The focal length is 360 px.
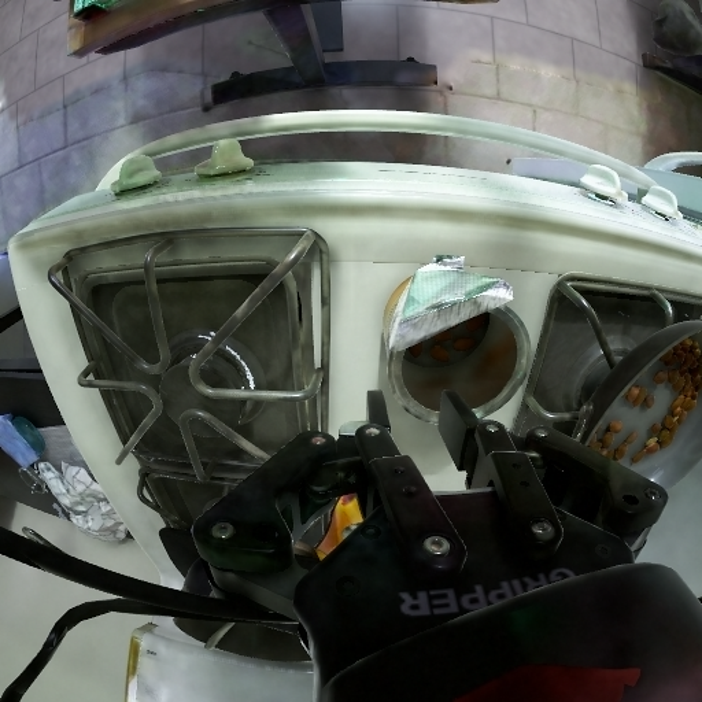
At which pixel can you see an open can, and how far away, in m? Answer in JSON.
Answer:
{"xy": [420, 388], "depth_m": 0.239}

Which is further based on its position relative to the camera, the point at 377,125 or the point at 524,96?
the point at 524,96

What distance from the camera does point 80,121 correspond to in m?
0.85

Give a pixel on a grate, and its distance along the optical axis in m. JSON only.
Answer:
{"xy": [324, 255], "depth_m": 0.226}

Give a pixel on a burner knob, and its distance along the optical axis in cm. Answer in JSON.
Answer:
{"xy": [144, 170], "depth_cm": 25.3}

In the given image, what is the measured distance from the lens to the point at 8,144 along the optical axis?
0.83 m

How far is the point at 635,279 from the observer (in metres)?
0.23

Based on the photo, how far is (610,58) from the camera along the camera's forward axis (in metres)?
0.72

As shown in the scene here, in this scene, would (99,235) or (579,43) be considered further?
(579,43)

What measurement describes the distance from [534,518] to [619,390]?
0.588 ft

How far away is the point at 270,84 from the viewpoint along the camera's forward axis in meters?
0.75

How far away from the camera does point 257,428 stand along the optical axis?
0.33m

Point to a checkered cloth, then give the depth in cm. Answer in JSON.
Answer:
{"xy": [107, 521], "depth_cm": 61.1}

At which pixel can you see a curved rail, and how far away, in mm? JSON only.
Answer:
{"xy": [285, 128], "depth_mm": 295}

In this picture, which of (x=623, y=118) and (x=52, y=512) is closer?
(x=52, y=512)

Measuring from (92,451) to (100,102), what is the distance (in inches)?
49.75

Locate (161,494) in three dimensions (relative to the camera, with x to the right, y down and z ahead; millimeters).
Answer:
(-227, 171, 363)

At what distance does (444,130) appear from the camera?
0.29 m

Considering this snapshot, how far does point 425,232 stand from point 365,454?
0.533 feet

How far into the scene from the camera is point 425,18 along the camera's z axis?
742 millimetres

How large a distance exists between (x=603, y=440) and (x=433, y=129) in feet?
1.07

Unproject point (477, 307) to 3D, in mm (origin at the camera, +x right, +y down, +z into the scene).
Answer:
(65, -22, 176)
